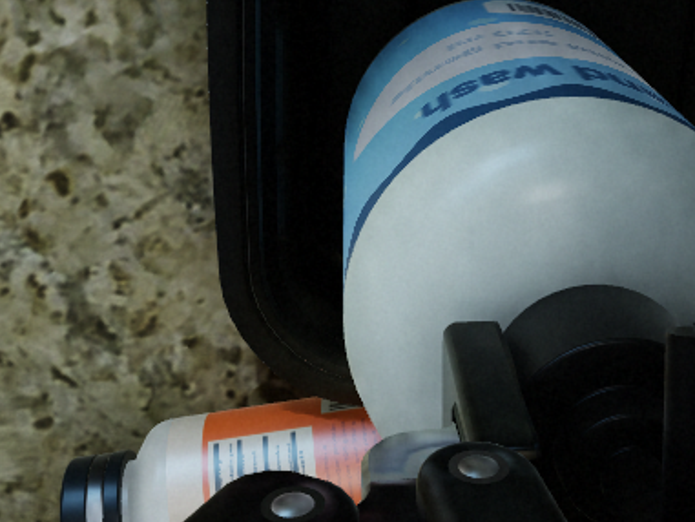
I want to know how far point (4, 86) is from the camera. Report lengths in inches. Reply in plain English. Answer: 12.0 in.
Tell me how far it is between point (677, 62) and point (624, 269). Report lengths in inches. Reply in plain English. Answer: About 5.8 in.
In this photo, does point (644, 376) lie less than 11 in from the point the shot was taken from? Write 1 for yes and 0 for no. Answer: 1
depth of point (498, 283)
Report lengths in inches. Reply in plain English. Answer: Maybe 6.6 in.
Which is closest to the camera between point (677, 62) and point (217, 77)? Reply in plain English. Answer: Going with point (217, 77).
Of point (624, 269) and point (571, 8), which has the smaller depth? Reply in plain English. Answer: It's point (624, 269).
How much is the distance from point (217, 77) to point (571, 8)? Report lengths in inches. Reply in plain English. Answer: That's roughly 3.5 in.
